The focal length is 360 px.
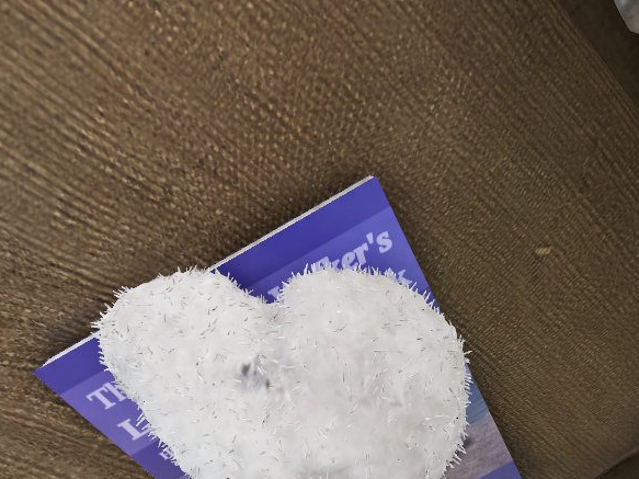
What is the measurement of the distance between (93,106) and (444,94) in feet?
0.426

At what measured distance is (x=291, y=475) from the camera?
0.271ft

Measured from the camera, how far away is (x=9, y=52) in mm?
133

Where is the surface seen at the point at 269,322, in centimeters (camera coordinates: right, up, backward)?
(-1.4, -2.6, -10.6)

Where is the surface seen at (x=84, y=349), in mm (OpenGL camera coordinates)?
(-90, -45, -147)

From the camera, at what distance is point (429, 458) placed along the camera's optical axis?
85 millimetres

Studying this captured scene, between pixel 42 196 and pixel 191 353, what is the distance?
0.290ft

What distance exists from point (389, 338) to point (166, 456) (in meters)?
0.136

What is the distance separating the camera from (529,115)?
15.6 centimetres

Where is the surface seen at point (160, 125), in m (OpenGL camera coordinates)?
(-0.055, 0.038, -0.142)

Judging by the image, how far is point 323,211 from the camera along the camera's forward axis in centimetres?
14.3

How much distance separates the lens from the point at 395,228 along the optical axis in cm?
14.6

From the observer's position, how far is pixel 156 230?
155mm

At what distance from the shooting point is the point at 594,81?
15.8cm

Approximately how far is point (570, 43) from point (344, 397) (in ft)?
0.568

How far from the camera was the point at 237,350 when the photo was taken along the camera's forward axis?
100mm

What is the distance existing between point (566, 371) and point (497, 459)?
6.4 cm
